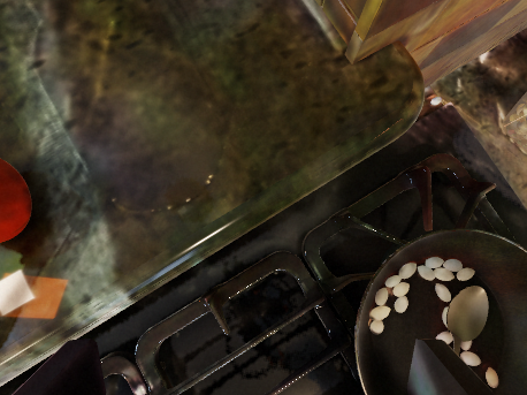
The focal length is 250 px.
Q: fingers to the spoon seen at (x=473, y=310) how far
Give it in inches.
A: 10.8 inches
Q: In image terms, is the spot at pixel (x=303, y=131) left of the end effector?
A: no
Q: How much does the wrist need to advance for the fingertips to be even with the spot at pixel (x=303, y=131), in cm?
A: 9.6 centimetres
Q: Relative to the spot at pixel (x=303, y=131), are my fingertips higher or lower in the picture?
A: lower
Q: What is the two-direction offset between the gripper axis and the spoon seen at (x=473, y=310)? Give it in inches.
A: right: 8.3 inches / down: 3.9 inches
